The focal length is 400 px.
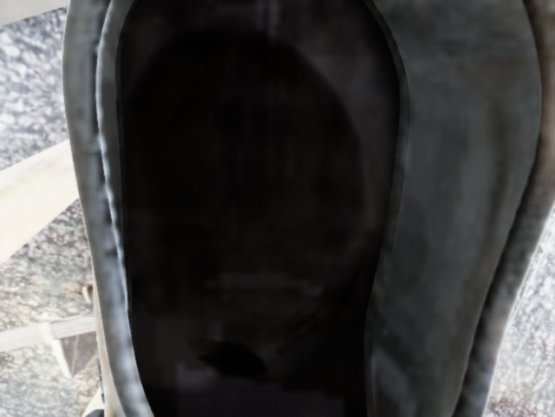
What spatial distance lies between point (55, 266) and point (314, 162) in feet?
2.339

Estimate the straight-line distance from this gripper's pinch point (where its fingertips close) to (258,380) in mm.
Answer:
30

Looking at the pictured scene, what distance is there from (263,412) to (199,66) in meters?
0.113

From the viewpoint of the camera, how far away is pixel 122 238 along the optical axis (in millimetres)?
106

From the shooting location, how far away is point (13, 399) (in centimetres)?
76.3

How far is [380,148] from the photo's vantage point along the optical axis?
10.4cm

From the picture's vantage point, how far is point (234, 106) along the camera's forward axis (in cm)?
10.0

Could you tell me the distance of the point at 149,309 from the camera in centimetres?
12.1

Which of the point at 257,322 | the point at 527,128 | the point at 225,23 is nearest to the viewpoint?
the point at 527,128

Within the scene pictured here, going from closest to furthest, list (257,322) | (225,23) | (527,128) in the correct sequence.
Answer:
(527,128), (225,23), (257,322)

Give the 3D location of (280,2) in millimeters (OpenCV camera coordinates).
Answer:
(1, -47, 93)

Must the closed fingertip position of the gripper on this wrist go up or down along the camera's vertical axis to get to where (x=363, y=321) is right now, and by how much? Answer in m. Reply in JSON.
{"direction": "up", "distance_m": 0.019}

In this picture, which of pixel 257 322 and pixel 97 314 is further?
pixel 257 322

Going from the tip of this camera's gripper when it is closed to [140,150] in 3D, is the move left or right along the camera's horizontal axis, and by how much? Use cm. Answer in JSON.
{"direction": "left", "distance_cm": 3.2}

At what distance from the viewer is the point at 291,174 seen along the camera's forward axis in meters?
0.106

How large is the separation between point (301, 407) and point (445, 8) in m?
0.125

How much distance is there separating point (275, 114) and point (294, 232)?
1.28 inches

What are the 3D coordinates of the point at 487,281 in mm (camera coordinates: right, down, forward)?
(34, 12, 64)

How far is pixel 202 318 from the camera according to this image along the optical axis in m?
0.123

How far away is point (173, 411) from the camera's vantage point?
0.136 metres

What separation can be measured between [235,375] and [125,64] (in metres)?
0.099

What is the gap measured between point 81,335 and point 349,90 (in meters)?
0.781

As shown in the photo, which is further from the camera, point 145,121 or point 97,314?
point 145,121

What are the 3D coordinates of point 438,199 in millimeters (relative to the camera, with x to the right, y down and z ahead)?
(35, -2, 88)

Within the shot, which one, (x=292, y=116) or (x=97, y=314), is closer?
(x=97, y=314)

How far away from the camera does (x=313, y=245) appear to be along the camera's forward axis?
4.46 inches

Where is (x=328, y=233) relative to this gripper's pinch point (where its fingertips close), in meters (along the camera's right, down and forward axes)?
(0.017, -0.047, 0.009)
